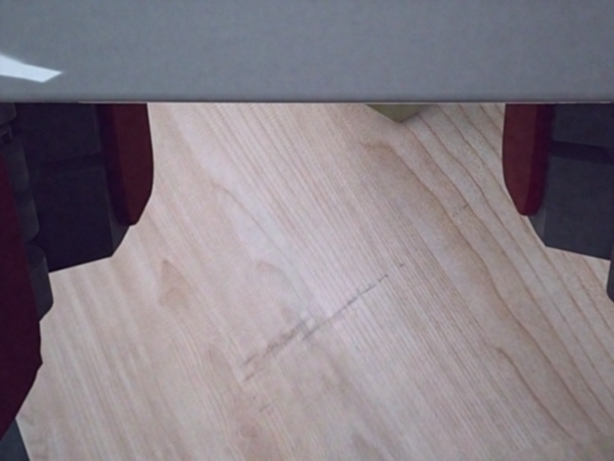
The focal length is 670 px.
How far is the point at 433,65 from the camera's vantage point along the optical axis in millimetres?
42

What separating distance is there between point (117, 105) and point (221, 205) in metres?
0.32

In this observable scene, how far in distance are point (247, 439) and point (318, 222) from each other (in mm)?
137

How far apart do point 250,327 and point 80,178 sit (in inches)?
12.19

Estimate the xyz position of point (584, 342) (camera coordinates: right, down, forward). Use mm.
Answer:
(129, 52, 314)

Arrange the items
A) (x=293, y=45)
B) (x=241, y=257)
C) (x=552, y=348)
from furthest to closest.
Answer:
(x=241, y=257)
(x=552, y=348)
(x=293, y=45)

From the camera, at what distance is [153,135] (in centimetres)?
46.9

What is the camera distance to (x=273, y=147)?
416 mm

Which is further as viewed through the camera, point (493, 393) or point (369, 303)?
point (369, 303)

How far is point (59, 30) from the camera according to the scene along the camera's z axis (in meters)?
0.04

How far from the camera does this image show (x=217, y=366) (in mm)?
420

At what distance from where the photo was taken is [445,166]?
0.36m

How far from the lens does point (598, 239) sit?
0.352 feet

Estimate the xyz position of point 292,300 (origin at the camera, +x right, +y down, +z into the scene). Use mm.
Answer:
(-8, 42, 397)

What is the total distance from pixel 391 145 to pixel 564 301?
0.12 meters

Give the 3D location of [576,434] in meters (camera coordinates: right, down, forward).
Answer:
(0.125, 0.095, 0.311)

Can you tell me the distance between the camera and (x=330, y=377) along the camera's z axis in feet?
1.24

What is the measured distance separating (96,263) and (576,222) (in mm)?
424

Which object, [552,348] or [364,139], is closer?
[552,348]

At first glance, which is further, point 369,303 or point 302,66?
point 369,303

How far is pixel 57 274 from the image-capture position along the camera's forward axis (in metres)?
0.50

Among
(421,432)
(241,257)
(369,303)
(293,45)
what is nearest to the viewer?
(293,45)

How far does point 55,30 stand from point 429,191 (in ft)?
1.08
